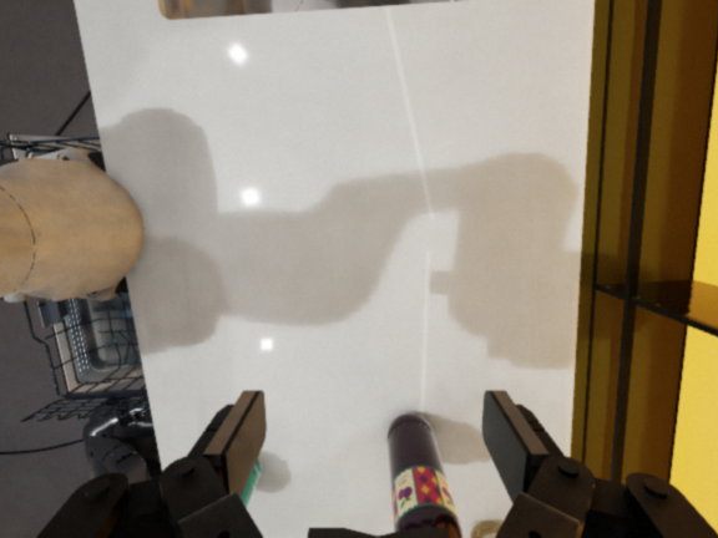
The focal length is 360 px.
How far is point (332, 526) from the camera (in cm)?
51.7
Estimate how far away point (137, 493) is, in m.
0.093
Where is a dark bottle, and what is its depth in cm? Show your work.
Location: (410, 435)
Edges: (390, 479), (444, 474)
Apparent span = sqrt((444 - 390)^2 + (479 - 474)^2) = 54 px
True span: about 5.9 cm
Depth = focal length * true span / apparent span = 360 * 5.9 / 54 = 39.3 cm
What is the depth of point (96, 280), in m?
0.410
